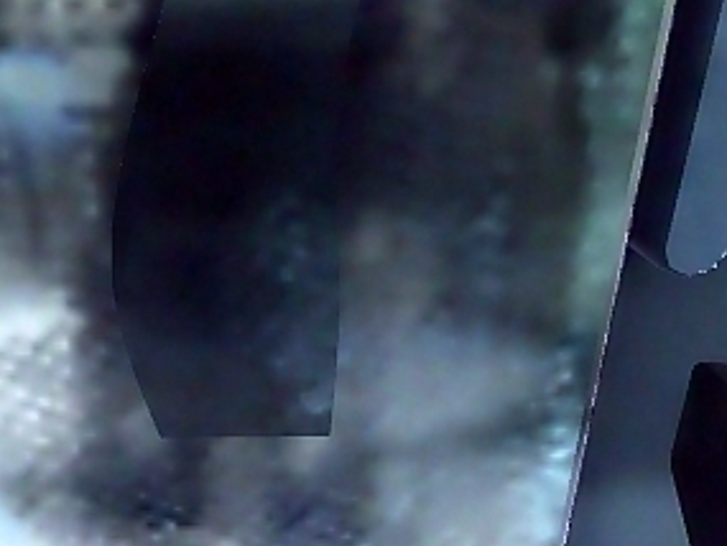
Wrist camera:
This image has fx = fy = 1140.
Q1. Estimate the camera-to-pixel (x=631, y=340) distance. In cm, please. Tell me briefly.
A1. I'd estimate 13.9 centimetres.

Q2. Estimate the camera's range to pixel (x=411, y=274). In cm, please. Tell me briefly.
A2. Maybe 11.4 centimetres.

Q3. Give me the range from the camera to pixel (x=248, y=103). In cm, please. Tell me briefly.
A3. Its depth is about 9.9 centimetres.

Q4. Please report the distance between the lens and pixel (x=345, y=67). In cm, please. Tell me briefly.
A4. I'd say 10.0 centimetres.

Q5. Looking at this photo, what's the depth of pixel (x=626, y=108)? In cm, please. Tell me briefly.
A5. Somewhere near 10.5 centimetres.

